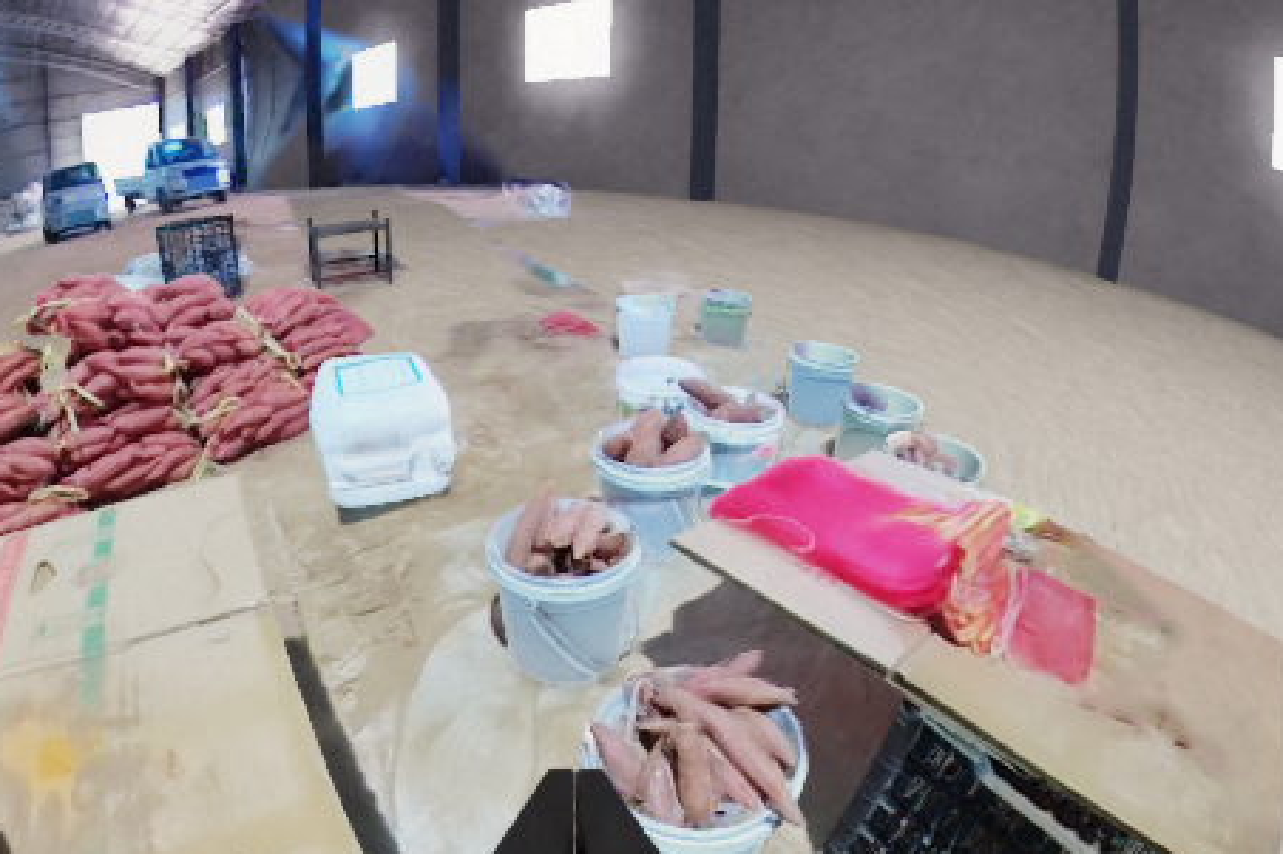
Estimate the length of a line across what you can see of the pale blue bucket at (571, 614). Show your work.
Physical size ≈ 17.3 cm
Edge pixels: (500, 590), (629, 598)
Size in the image = √((629 − 500)² + (598 − 590)²) = 129 px
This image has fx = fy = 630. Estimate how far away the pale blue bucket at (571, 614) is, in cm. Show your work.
Distance = focal length × physical size / size in the image = 630 × 17.3 / 129 = 84.5 cm
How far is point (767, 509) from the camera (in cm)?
75.0
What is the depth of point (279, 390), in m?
1.53
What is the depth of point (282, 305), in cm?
172.7
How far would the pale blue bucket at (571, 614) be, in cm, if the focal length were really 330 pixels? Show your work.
Distance = focal length × physical size / size in the image = 330 × 17.3 / 129 = 44.3 cm
